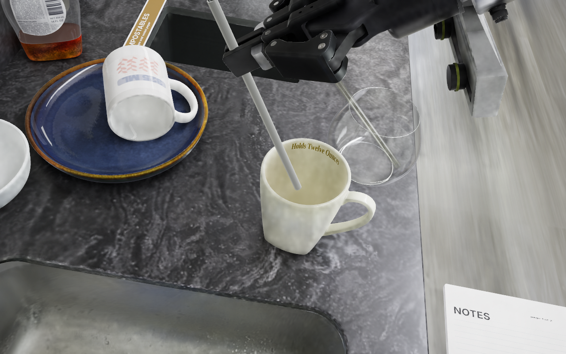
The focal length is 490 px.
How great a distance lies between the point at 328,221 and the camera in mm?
510

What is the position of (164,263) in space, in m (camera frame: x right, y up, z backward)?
(-0.130, -0.096, -0.535)

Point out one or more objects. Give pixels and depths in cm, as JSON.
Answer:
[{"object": "thin grey straw", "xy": [249, 84], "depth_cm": 40.9}, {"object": "beige mug", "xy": [306, 219], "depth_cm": 48.6}, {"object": "white mug", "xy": [128, 78], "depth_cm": 58.3}, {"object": "clear straw", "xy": [339, 86], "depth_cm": 55.8}]

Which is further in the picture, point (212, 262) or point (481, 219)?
point (481, 219)

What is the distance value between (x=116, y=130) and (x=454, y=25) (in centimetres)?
41.3

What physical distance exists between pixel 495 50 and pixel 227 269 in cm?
34.7

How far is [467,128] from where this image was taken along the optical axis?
2.041 metres

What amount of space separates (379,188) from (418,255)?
0.104m

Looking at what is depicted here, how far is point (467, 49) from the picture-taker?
13.81 inches

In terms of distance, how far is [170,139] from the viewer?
637mm

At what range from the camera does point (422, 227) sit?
169.0cm

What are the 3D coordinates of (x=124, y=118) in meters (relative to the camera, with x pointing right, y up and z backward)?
(-0.208, 0.077, -0.636)

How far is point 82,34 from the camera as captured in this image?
0.771 m

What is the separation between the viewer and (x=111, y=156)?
608 millimetres

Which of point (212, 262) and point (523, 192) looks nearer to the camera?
point (212, 262)

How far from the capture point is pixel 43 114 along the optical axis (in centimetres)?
63.0

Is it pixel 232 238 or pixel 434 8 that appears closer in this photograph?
pixel 434 8

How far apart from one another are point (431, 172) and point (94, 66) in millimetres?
1443
